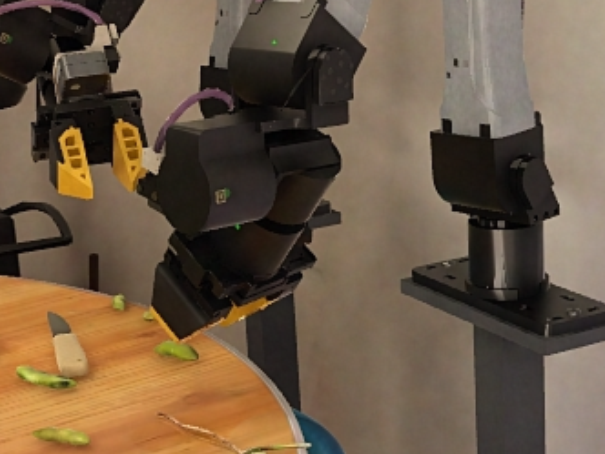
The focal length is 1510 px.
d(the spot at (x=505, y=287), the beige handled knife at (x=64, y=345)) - 358 mm
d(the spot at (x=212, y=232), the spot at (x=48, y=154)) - 361 mm
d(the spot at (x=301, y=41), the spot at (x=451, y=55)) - 210 mm
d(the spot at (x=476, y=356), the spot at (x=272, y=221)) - 289 mm
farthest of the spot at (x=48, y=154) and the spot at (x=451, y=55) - The spot at (x=48, y=154)
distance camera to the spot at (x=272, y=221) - 1070 mm
